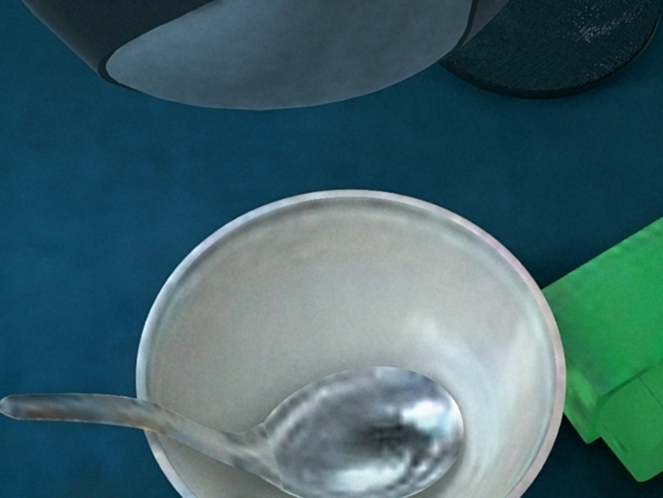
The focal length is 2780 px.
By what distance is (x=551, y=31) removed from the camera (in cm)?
84.5

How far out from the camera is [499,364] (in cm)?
79.6

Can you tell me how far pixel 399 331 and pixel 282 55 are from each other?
0.346m

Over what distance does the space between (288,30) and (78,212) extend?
0.389m

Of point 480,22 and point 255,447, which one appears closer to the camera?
point 480,22

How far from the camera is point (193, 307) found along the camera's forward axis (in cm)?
78.7

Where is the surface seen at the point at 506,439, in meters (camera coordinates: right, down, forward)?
(0.049, 0.054, 0.787)

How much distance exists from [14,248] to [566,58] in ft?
0.589

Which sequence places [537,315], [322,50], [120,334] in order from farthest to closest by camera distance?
1. [120,334]
2. [537,315]
3. [322,50]

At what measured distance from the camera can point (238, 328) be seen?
0.805 m

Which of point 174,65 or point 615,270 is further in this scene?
point 615,270

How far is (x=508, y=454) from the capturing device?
781mm

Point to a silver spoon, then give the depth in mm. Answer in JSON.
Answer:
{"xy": [315, 432], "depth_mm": 809}

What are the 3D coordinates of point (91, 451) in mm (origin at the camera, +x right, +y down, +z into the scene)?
(-70, 59, 810)

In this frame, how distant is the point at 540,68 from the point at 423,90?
0.038 meters

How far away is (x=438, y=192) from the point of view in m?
0.860

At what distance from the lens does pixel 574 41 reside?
852 millimetres

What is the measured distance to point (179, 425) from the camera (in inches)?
29.89
